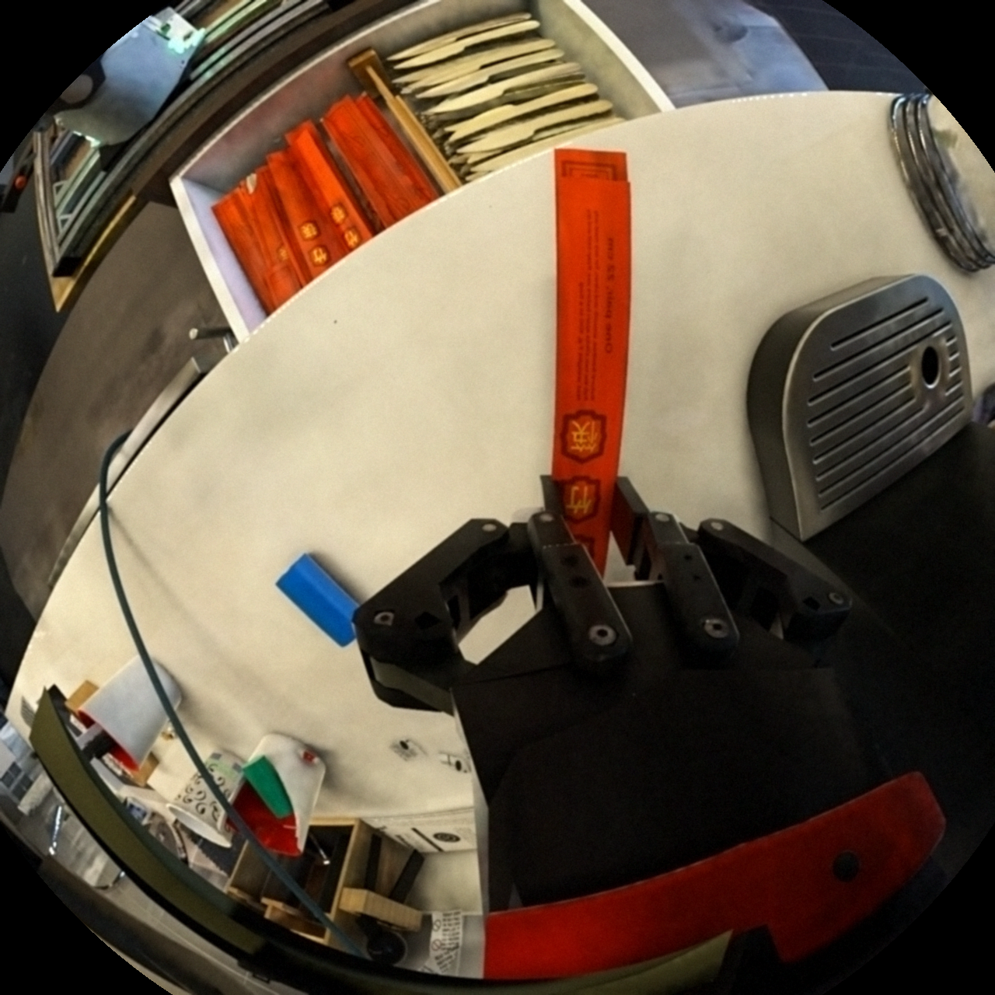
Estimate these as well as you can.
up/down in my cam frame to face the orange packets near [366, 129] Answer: up
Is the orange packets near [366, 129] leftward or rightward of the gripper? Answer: left
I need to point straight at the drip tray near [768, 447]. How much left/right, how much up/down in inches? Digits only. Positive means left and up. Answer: -4.4, +0.7
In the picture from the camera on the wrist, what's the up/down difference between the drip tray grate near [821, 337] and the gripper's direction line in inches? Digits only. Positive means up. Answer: +3.3
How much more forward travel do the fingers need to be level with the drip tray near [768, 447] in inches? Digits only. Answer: 1.1
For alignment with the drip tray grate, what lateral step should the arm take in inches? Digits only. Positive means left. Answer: -4.9
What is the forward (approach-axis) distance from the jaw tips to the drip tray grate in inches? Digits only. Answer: 0.5
